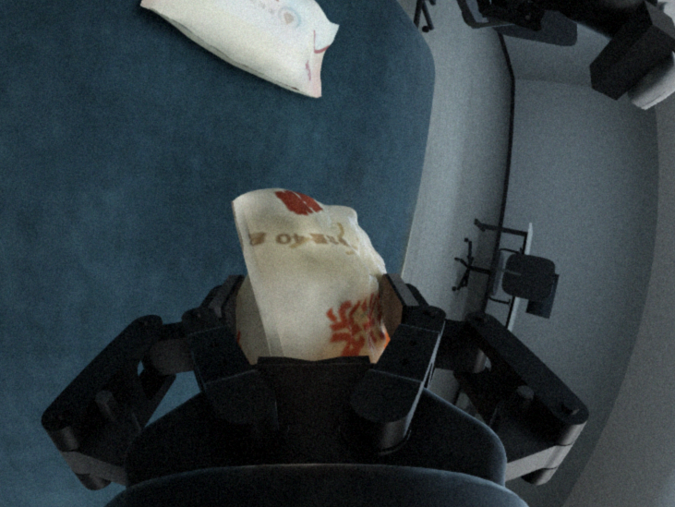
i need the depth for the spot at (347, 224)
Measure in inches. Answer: 5.6 inches
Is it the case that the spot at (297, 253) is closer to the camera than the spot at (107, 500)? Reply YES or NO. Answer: YES
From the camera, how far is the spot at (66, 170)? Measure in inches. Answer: 5.5 inches
